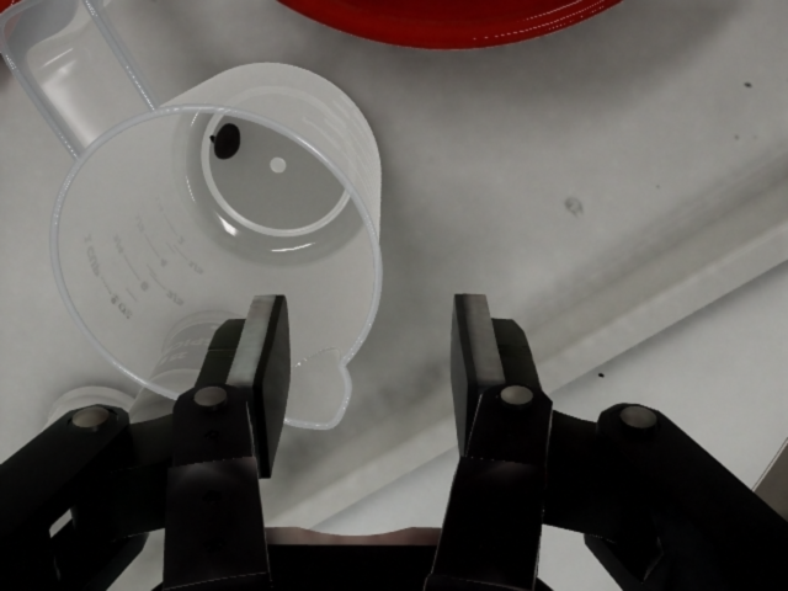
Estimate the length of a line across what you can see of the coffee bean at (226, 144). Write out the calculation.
Physical size: about 1.1 cm
Edges: (226, 123), (226, 158)
Apparent size = 158 - 123 = 35 px
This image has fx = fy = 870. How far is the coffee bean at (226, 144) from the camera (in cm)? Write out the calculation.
Depth = focal length * physical size / apparent size = 870 * 1.1 / 35 = 27.3 cm
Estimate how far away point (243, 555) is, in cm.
10.4
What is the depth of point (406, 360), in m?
0.317
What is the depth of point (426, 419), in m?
0.310
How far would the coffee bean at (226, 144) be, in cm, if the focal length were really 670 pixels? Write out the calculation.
Depth = focal length * physical size / apparent size = 670 * 1.1 / 35 = 21.1 cm
